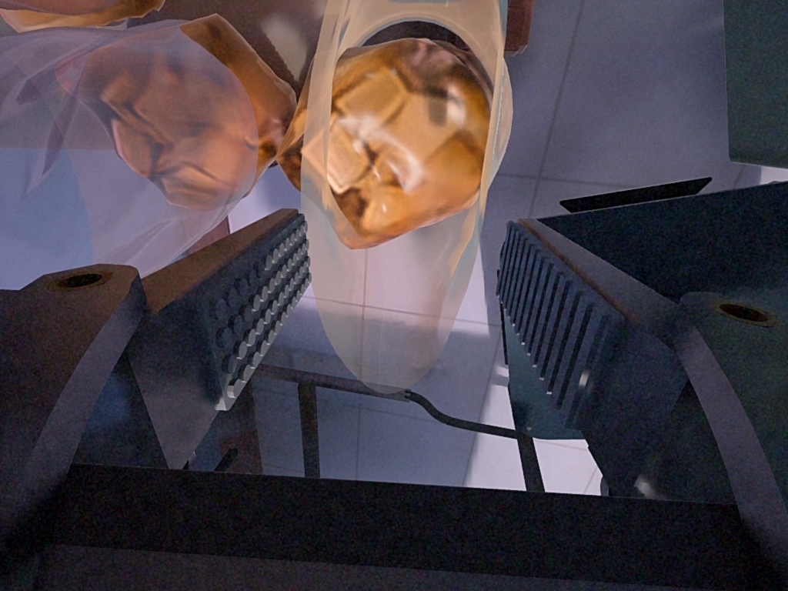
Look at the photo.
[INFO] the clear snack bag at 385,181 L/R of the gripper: Left
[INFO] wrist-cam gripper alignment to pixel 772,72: Right by 120 millimeters, up by 49 millimeters
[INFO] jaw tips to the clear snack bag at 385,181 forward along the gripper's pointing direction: 111 millimeters
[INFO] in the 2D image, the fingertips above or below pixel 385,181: Below
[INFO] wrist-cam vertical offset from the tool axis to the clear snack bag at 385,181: Up by 4 millimeters
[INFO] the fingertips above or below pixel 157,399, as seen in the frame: Above
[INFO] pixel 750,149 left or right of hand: Right
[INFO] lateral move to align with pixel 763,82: Right by 121 millimeters
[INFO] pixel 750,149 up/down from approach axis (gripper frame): Up by 25 millimeters
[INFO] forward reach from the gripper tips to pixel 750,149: 51 millimeters
